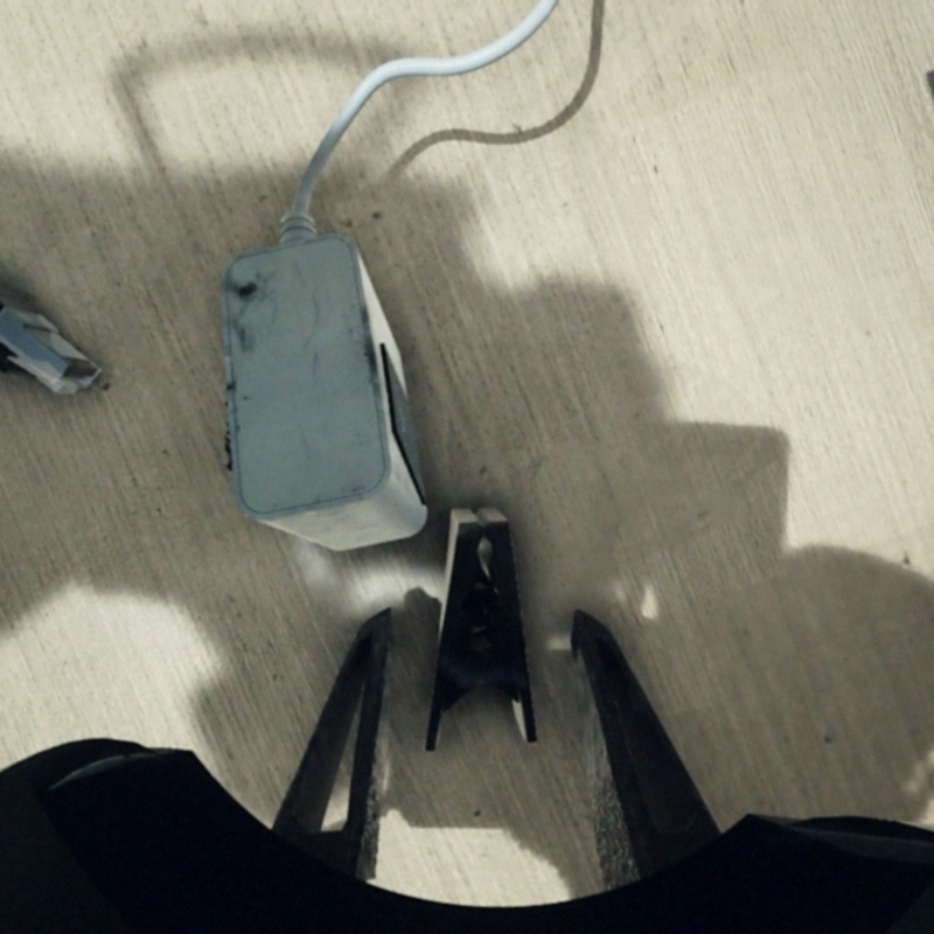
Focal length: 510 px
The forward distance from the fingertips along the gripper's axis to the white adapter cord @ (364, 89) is 5.0 cm.
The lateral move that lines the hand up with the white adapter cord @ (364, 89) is 2.7 cm to the left.
